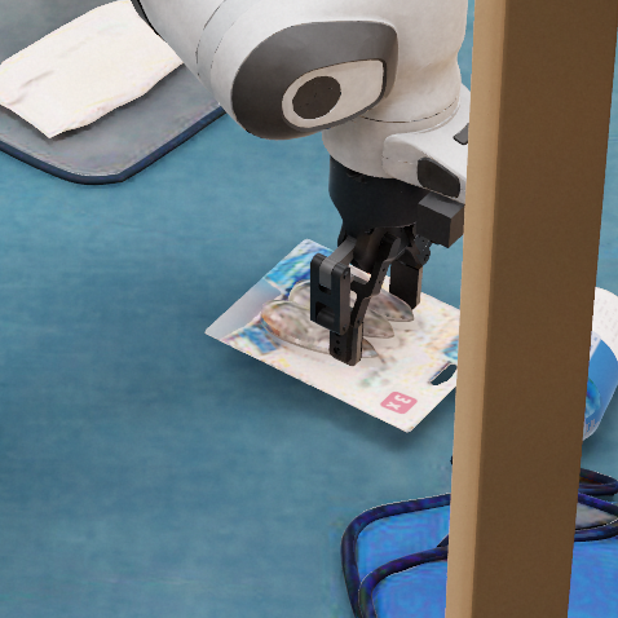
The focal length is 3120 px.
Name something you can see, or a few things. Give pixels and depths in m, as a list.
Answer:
- white packet (67, 63): 2.375 m

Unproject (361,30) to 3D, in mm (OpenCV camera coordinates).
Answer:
(32, -171, 1908)

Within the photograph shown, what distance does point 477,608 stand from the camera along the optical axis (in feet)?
3.82

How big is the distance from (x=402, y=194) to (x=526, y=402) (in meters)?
0.93

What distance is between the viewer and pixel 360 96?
1.93 m

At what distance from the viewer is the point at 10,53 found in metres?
2.42

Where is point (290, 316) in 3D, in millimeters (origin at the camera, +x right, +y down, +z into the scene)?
(-13, 5, 2144)

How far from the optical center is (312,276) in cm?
205.5

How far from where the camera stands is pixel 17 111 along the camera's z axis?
7.720ft

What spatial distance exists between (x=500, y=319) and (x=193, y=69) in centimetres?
90.1

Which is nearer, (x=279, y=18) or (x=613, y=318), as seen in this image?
(x=279, y=18)

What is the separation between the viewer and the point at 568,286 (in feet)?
3.53

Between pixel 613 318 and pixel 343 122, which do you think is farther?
pixel 613 318

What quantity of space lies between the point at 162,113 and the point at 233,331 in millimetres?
279

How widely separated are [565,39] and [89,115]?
1.37 metres

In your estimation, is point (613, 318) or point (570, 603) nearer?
point (570, 603)

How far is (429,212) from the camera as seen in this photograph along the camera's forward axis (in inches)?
78.38

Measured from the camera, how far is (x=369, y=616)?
1963mm
